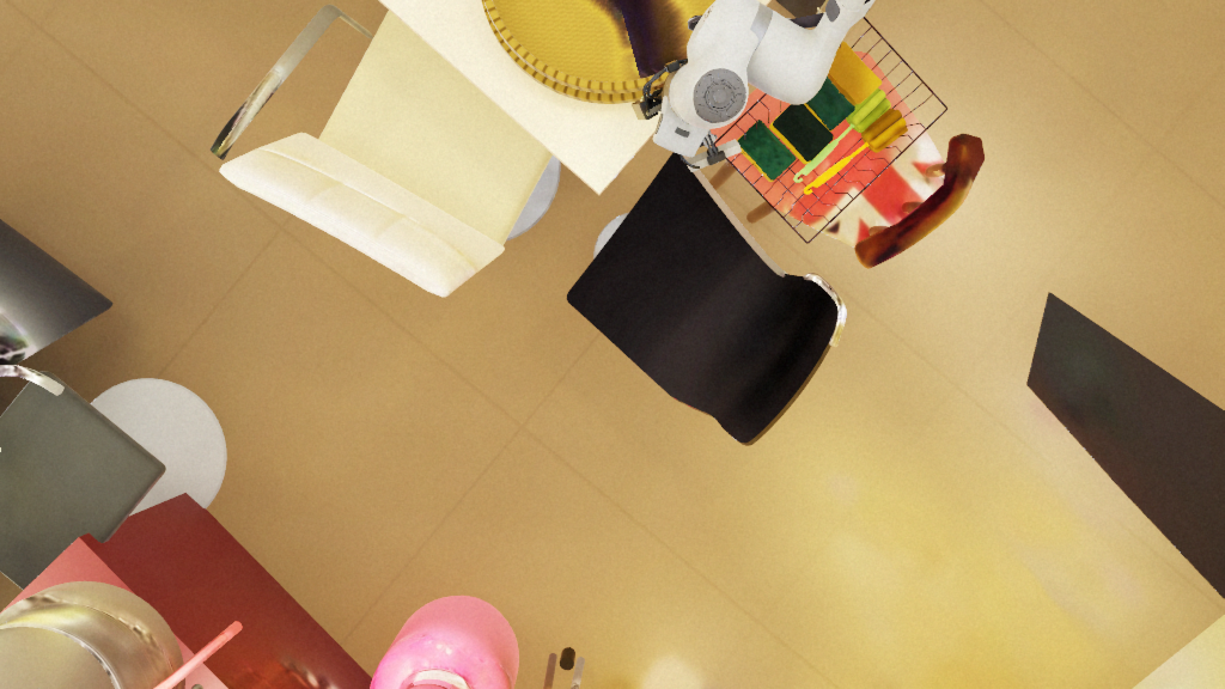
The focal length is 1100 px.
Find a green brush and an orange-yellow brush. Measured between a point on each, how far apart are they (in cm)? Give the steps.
Green brush: at (879, 103), depth ≈ 210.5 cm
Orange-yellow brush: at (888, 121), depth ≈ 209.7 cm
Difference in the image plane ≈ 3.9 cm
Depth difference = 210.5 - 209.7 = 0.8 cm
Distance = √(difference in the image plane² + depth difference²) = √(3.9² + 0.8²) = 4.0 cm
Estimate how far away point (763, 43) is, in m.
1.42
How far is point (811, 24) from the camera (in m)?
1.45
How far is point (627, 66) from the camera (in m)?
1.77
